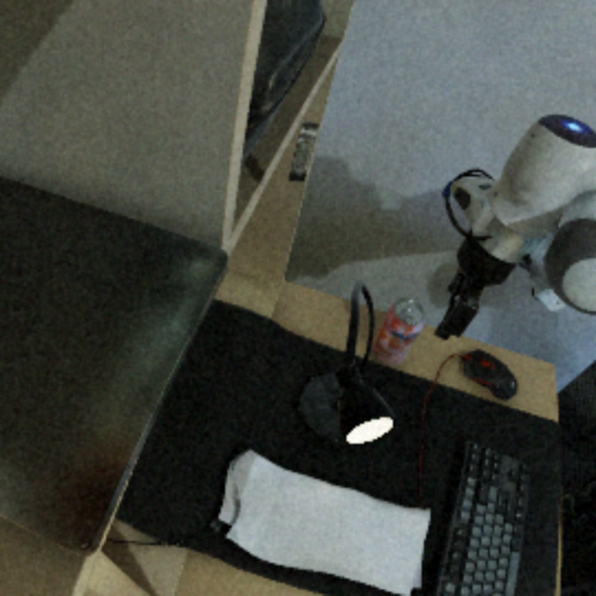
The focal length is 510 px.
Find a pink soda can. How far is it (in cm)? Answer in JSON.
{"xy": [405, 321], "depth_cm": 80.4}
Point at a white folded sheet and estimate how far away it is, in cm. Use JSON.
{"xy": [301, 515], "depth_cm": 67.2}
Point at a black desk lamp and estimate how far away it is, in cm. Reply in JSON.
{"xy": [360, 411], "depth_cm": 27.4}
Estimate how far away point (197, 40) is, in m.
0.203
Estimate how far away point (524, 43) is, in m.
0.850
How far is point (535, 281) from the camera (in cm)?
59.1
